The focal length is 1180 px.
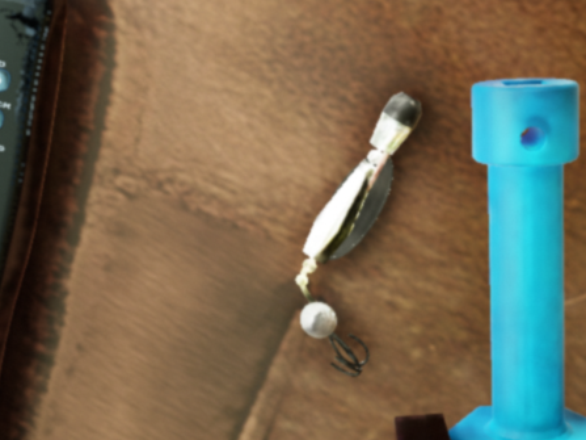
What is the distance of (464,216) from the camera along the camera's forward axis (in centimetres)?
28.8

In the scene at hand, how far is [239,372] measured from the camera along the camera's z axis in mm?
306

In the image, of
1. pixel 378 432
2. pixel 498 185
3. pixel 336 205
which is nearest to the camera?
pixel 498 185

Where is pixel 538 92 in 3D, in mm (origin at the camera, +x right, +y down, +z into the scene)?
(31, -16, 148)

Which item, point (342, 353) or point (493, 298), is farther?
point (342, 353)

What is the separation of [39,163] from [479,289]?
4.43 inches

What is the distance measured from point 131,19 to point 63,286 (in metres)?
0.07

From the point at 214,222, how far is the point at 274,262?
0.02m

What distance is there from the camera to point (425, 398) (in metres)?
0.30

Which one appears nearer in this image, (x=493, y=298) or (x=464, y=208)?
(x=493, y=298)

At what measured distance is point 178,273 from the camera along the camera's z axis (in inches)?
11.92

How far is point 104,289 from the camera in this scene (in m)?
0.31

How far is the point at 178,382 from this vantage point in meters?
0.31

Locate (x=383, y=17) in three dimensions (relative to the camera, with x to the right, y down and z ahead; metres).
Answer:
(0.022, -0.048, 0.281)

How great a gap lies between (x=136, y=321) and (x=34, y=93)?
0.07m

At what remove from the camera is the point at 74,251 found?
30.6 centimetres

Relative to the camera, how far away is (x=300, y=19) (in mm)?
284
